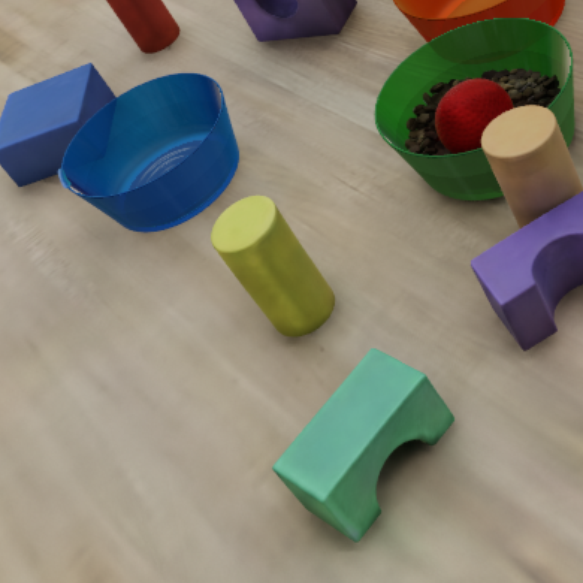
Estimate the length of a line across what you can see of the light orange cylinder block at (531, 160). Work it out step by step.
Actual size ≈ 5.4 cm
Opposite edges: (508, 110), (553, 207)
Size in pixels = √((553 - 508)² + (207 - 110)²) = 107 px
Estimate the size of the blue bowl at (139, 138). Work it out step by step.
Actual size ≈ 11.4 cm
Opposite edges: (77, 195), (230, 119)
Size in pixels = √((230 - 77)² + (195 - 119)²) = 171 px
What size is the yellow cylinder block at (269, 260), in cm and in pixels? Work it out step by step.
Actual size ≈ 8.4 cm
Opposite edges: (230, 206), (318, 328)
Size in pixels = √((318 - 230)² + (328 - 206)²) = 150 px
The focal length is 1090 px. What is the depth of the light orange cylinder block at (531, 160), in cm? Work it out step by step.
Depth = focal length · actual size / size in pixels = 1090 · 5.4 / 107 = 55.0 cm
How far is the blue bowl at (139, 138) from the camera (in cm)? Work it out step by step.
Depth = focal length · actual size / size in pixels = 1090 · 11.4 / 171 = 72.7 cm
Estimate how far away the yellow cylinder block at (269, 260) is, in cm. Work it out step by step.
Depth = focal length · actual size / size in pixels = 1090 · 8.4 / 150 = 61.0 cm
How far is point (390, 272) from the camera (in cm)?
61.7
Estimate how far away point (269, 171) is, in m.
0.726
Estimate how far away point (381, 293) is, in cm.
60.8
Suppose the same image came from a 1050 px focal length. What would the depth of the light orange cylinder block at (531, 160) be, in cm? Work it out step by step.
Depth = focal length · actual size / size in pixels = 1050 · 5.4 / 107 = 53.0 cm
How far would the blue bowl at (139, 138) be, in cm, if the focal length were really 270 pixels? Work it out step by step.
Depth = focal length · actual size / size in pixels = 270 · 11.4 / 171 = 18.0 cm
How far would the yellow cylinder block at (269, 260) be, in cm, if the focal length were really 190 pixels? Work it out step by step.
Depth = focal length · actual size / size in pixels = 190 · 8.4 / 150 = 10.6 cm
